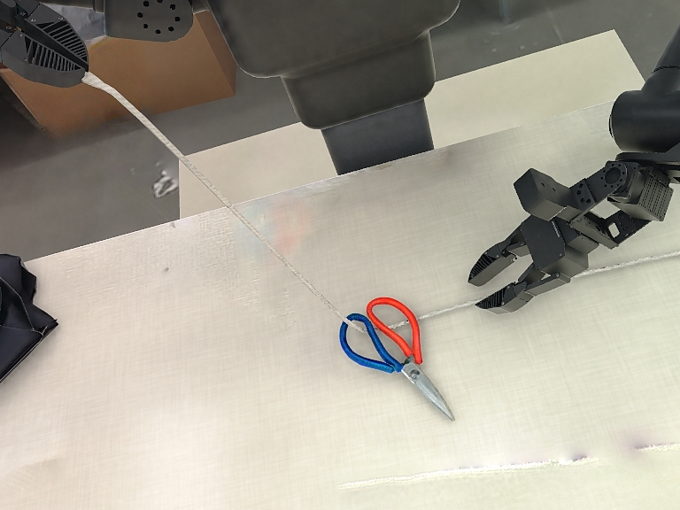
Between the cord at x=96, y=82 and the spot at pixel x=601, y=82, the one lying at greater depth is the spot at pixel x=601, y=82.
The camera is separated from the spot at pixel x=126, y=33 by 95 centimeters.
The spot at pixel x=1, y=261 appears at a camera distance of 123 centimeters.
Between the spot at pixel x=664, y=137 and the spot at pixel x=208, y=50, the one that lies farther from the camera is the spot at pixel x=208, y=50.
In camera coordinates, the spot at pixel x=617, y=87 has a depth of 159 centimeters.
